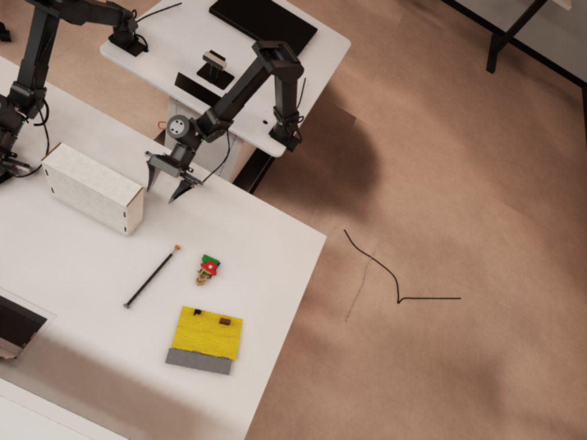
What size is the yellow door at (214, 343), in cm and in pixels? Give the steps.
Real size ~ 15.5 cm
Opposite edges: (174, 334), (237, 348)
Size in the image = sqrt((237 - 174)**2 + (348 - 334)**2) = 65 px
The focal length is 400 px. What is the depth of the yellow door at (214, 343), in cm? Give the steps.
Depth = focal length * real size / size in the image = 400 * 15.5 / 65 = 95.4 cm
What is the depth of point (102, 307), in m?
0.93
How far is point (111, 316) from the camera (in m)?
0.92
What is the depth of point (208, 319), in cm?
98.9
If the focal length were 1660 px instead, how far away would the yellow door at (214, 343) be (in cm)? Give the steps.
Depth = focal length * real size / size in the image = 1660 * 15.5 / 65 = 395.8 cm
